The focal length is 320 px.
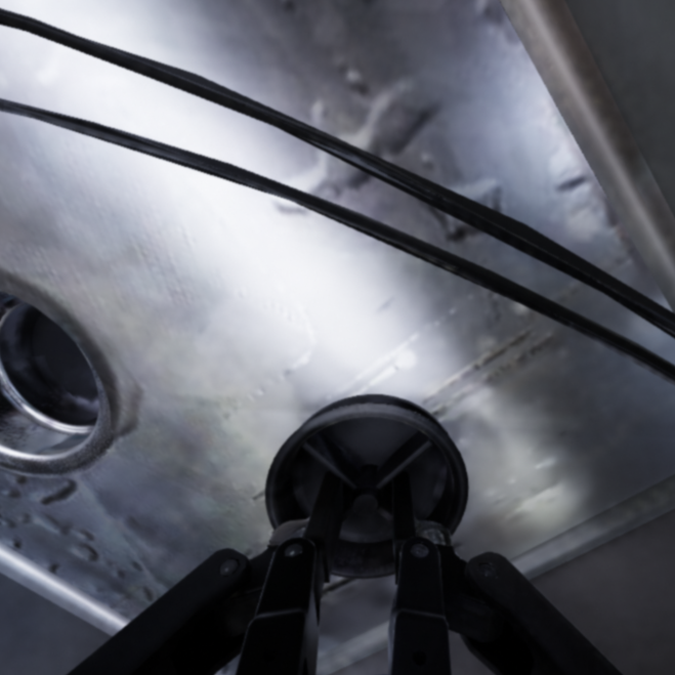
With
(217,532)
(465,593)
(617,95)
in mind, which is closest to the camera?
(465,593)

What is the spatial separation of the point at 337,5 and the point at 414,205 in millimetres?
62

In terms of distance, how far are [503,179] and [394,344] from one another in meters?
0.075

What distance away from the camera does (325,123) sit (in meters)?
0.129

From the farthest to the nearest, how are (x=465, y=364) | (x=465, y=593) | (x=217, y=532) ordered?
(x=217, y=532), (x=465, y=364), (x=465, y=593)

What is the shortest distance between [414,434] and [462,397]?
33 mm

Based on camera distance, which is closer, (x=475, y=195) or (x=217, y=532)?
(x=475, y=195)

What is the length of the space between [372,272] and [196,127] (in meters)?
0.082

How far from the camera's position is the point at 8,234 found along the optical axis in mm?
170

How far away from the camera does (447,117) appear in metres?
0.119

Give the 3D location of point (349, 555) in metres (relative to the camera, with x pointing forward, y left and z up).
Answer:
(0.140, -0.010, -0.106)

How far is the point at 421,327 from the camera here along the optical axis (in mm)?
139

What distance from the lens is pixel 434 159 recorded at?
122 millimetres

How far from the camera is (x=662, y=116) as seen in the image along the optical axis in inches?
3.44

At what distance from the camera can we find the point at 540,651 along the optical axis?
0.055 meters

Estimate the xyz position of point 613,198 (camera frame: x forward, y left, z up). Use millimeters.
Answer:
(111, -104, 50)

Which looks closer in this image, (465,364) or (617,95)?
(617,95)

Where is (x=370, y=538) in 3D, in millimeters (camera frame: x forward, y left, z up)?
(145, -20, -102)

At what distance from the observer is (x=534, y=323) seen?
12.7 cm

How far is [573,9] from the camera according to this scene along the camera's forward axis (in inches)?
3.82

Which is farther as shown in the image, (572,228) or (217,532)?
(217,532)

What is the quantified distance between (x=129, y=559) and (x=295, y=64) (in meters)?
0.282

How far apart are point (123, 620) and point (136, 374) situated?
19.3 centimetres
